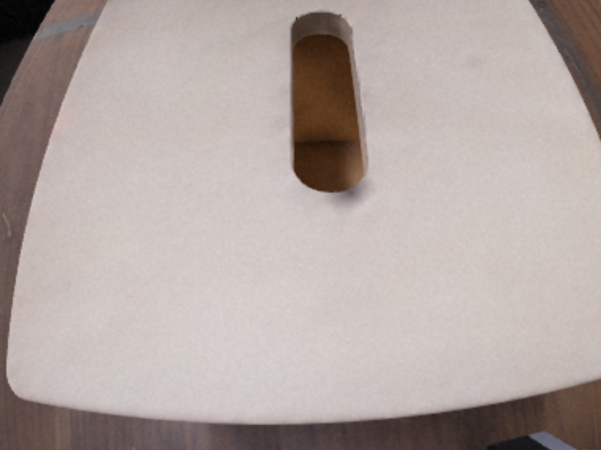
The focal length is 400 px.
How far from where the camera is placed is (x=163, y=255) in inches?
3.03

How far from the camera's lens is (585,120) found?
3.39 inches

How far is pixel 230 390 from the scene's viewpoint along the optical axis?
66mm

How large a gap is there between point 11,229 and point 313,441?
0.216m

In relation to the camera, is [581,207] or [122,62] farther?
[122,62]

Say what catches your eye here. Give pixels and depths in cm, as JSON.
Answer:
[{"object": "light wooden box", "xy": [151, 213], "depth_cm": 8.1}]

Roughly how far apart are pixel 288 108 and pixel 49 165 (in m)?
0.063

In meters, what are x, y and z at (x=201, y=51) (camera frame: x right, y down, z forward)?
(-0.027, -0.047, 0.099)

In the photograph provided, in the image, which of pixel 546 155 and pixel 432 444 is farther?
pixel 432 444

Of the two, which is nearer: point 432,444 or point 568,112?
point 568,112

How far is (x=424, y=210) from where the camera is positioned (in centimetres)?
7.8

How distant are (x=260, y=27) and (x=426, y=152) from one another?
0.191 feet

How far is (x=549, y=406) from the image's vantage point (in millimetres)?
156

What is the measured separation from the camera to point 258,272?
0.075 meters

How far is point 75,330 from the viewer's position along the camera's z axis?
71 mm

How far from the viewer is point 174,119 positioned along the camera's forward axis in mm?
90

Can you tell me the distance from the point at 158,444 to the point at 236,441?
0.125 ft

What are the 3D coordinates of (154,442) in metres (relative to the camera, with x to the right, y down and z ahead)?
(-0.070, 0.102, 0.160)
